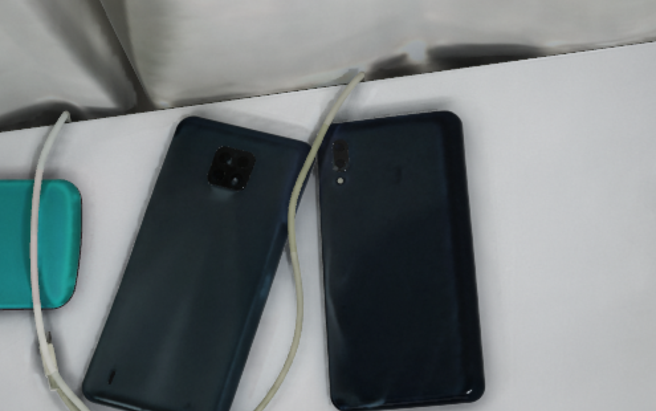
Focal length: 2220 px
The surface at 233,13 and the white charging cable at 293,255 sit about 14 cm from each other.
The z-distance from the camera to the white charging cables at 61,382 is 116 cm.
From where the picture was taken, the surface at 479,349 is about 114 cm away.
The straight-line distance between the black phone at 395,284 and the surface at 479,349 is 6 cm.
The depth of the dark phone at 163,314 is 116 cm.
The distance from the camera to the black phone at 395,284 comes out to 116 cm.
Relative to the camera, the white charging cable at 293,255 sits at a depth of 117 cm.
